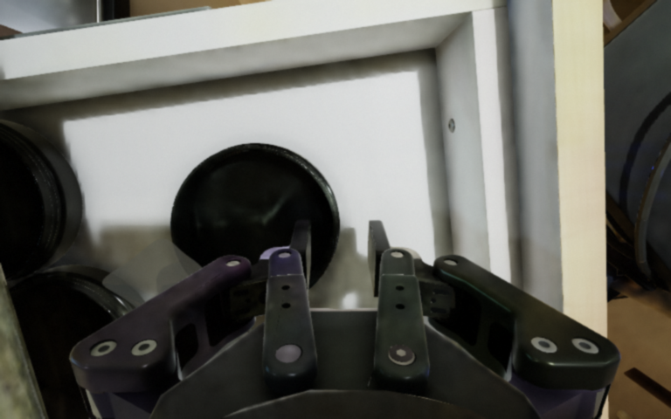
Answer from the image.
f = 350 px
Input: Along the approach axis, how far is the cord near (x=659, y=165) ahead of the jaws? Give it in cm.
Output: 2.1
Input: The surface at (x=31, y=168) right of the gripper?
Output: no
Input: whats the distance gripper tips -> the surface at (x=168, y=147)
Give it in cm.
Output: 12.0
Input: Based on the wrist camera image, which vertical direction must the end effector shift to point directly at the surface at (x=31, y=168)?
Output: up
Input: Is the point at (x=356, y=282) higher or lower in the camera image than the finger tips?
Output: lower
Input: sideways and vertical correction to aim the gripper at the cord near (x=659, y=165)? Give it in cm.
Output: 17.2 right; 3.3 up
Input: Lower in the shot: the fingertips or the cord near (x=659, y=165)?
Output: the fingertips
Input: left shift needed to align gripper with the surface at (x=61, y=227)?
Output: yes
